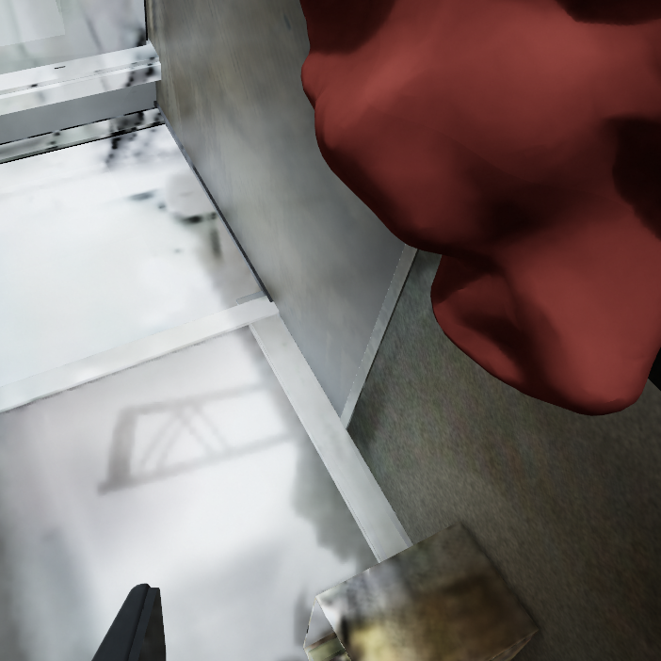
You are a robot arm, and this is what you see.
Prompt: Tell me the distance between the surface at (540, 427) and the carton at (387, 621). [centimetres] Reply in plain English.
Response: Straight-line distance, the surface at (540, 427) to the carton at (387, 621): 47 centimetres.

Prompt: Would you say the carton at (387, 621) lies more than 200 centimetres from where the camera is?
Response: No

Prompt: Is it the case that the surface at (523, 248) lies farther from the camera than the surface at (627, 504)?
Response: No

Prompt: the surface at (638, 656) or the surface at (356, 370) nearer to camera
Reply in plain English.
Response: Between the surface at (638, 656) and the surface at (356, 370), the one more in the foreground is the surface at (638, 656).

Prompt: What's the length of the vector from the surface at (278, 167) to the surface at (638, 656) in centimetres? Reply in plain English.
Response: From the surface at (278, 167) to the surface at (638, 656) it is 115 centimetres.

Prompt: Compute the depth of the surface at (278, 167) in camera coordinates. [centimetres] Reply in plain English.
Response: The camera sees the surface at (278, 167) at a depth of 174 centimetres.

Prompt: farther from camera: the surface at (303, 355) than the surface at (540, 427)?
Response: Yes

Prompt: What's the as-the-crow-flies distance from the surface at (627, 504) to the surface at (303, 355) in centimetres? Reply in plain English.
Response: The real-world distance between the surface at (627, 504) and the surface at (303, 355) is approximately 109 centimetres.

